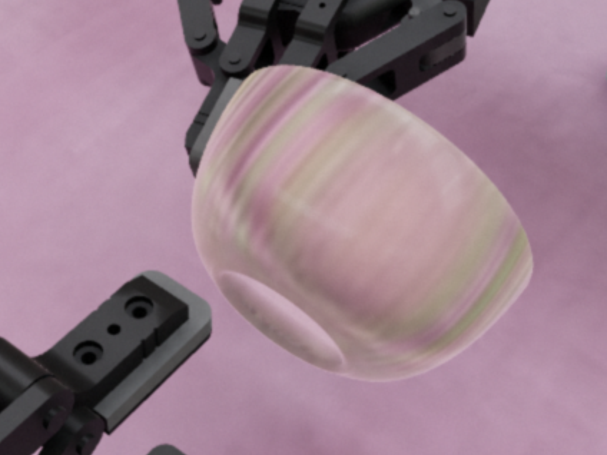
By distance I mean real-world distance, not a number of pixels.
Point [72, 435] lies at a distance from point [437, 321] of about 6 in.
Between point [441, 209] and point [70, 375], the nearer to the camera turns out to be point [70, 375].
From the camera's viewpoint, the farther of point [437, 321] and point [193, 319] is point [437, 321].
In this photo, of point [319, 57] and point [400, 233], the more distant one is point [319, 57].
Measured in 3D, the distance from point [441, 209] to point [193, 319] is 4 in.
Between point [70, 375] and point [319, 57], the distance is 8 in.
